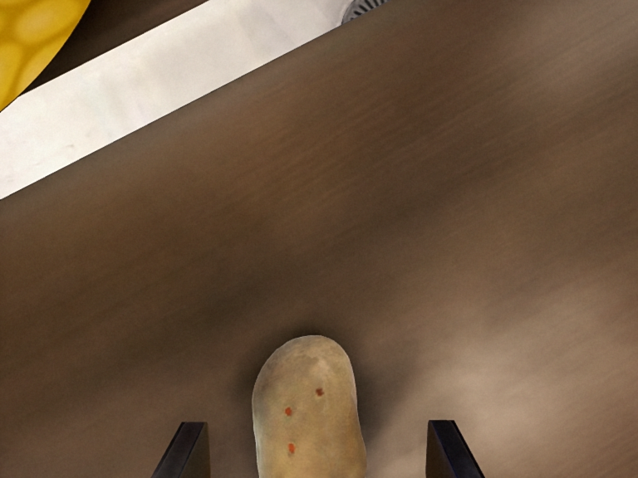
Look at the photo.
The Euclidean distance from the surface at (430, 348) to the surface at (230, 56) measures 920mm.
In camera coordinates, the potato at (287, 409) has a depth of 132mm.
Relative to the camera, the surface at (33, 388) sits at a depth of 166mm.
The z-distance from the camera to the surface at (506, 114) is 173mm.
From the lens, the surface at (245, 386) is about 164mm away.
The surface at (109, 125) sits 921mm from the camera.
